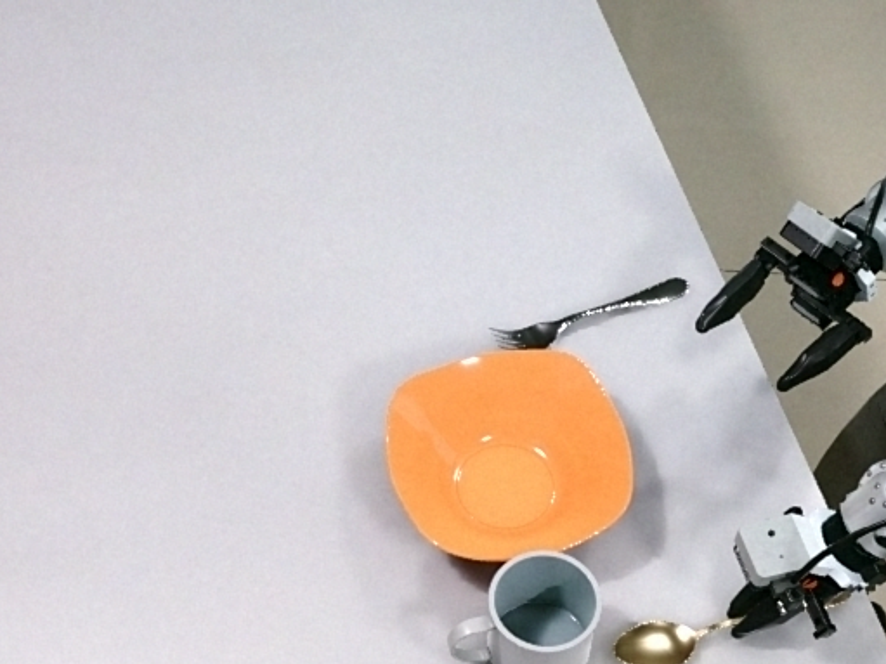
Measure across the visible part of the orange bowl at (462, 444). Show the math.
Real size ≈ 19.5 cm
Edge pixels: (390, 475), (625, 435)
Size in pixels = √((625 − 390)² + (475 − 435)²) = 238 px
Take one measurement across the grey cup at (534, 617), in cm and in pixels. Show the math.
Real size ≈ 9.0 cm
Edge pixels: (489, 596), (590, 644)
Size in pixels = √((590 − 489)² + (644 − 596)²) = 112 px
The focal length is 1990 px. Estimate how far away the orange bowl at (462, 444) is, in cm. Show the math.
Distance from the camera = focal length × real size ÷ size in pixels = 1990 × 19.5 ÷ 238 = 163.0 cm
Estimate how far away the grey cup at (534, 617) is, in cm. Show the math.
Distance from the camera = focal length × real size ÷ size in pixels = 1990 × 9.0 ÷ 112 = 159.9 cm
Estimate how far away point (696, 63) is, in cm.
286.8
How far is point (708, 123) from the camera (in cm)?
281.5
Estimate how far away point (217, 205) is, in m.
1.791
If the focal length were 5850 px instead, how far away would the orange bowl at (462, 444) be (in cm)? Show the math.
Distance from the camera = focal length × real size ÷ size in pixels = 5850 × 19.5 ÷ 238 = 479.3 cm
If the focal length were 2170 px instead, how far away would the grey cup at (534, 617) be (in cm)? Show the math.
Distance from the camera = focal length × real size ÷ size in pixels = 2170 × 9.0 ÷ 112 = 174.4 cm
